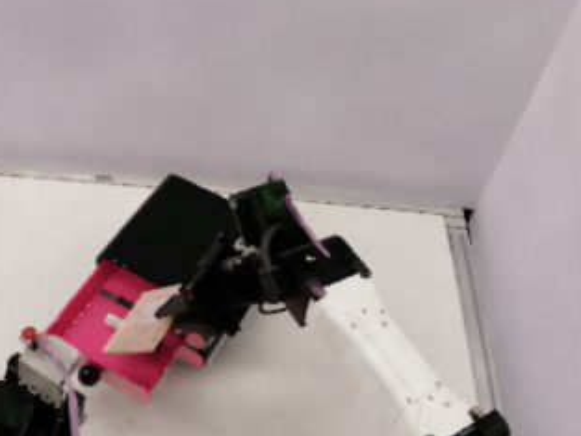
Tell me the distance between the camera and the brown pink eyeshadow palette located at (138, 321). That's 83.8 cm.
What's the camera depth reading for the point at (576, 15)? Maybe 100.7 cm.
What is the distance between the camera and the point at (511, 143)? Looks like 123.7 cm.
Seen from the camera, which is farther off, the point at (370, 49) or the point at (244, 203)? The point at (370, 49), by depth.
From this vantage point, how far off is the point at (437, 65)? I'd estimate 111.5 cm.
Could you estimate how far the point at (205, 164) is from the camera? I'd estimate 129.0 cm.
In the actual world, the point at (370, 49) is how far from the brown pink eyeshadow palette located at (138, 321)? Straight line: 58.1 cm.
